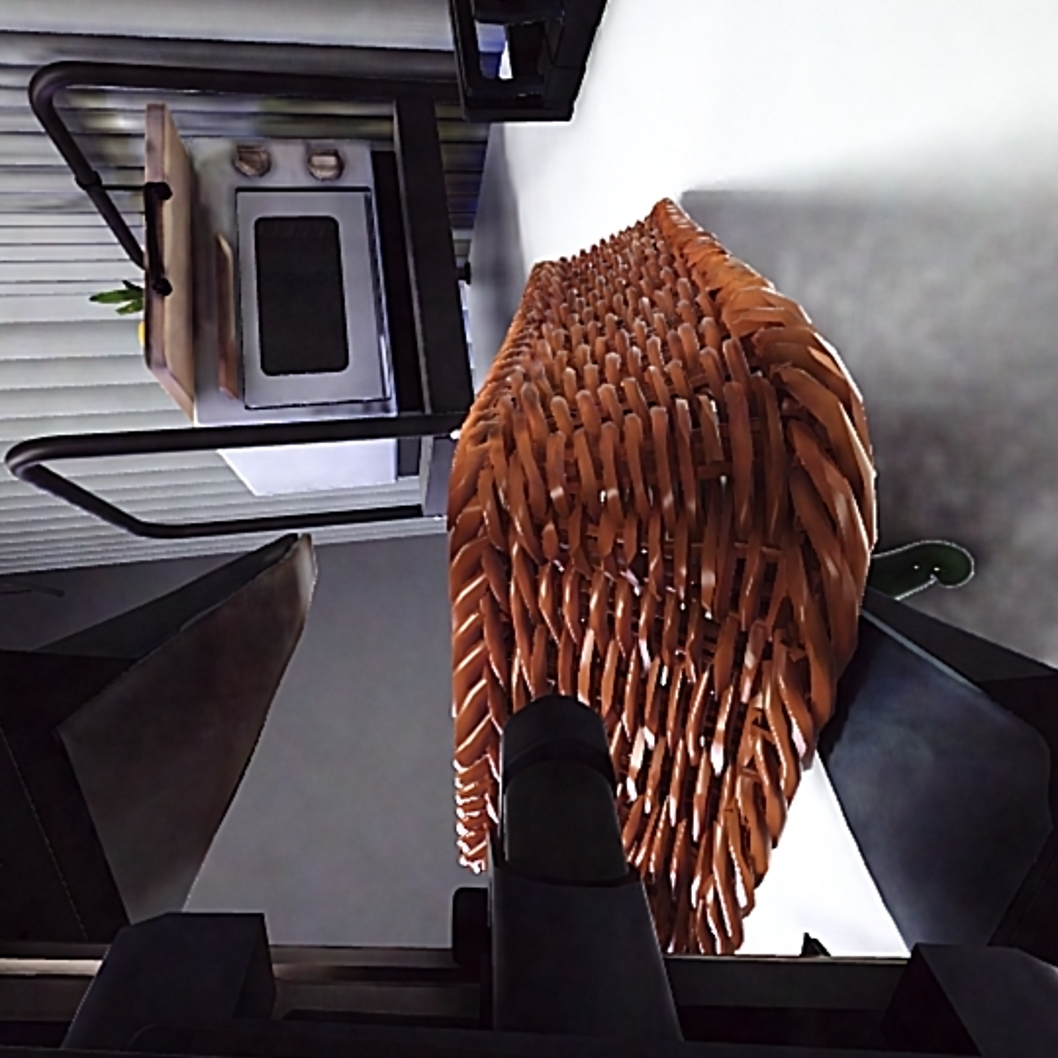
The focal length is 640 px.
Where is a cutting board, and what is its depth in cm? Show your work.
Position in the image: (175, 265)
Opposite edges: (161, 102), (170, 397)
Span in pixels = √((170 - 161)² + (397 - 102)²) = 295 px
True span ≈ 27.5 cm
Depth = focal length · true span / span in pixels = 640 · 27.5 / 295 = 59.7 cm
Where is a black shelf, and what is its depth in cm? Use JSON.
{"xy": [447, 355], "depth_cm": 57.7}
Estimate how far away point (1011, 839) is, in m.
0.071
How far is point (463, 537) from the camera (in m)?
0.123
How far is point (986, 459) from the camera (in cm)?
16.3
